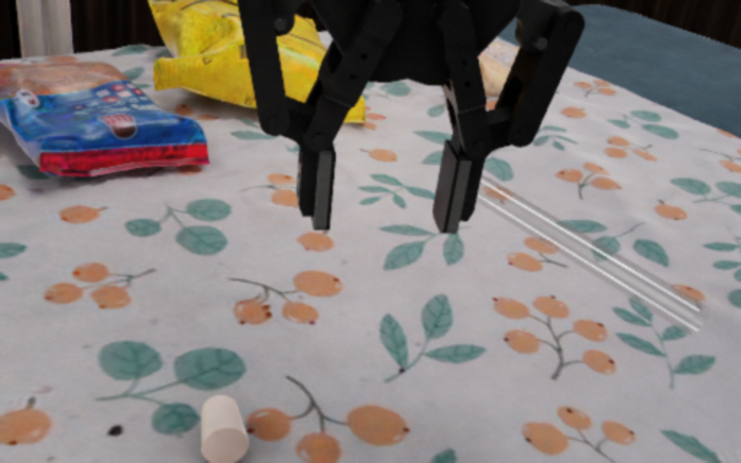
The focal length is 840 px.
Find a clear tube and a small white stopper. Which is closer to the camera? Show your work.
Clear tube: pixel (654, 288), depth ≈ 50.4 cm
Small white stopper: pixel (219, 447), depth ≈ 35.9 cm
Comparison: 35.9 < 50.4
Answer: small white stopper
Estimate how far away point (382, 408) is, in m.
0.409
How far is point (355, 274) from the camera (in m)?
0.514
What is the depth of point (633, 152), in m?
0.738
